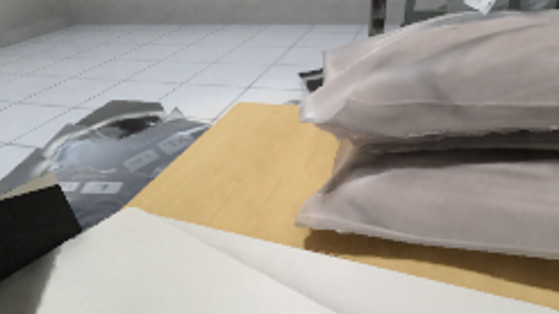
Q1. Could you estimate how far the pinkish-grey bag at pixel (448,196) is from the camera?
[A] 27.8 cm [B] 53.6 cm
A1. [A]

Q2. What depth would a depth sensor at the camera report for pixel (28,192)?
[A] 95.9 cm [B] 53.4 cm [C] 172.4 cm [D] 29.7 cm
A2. [D]

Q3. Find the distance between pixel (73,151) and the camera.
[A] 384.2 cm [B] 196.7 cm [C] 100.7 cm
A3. [C]

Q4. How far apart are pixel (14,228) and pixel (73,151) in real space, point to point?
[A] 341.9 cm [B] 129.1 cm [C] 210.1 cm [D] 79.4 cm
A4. [D]

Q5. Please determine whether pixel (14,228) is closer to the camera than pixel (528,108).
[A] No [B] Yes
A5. [A]

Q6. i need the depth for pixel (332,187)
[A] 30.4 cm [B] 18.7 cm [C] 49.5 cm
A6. [A]

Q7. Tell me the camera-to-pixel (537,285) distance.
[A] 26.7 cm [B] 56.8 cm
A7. [A]

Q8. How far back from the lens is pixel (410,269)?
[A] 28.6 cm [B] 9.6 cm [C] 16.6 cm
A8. [A]

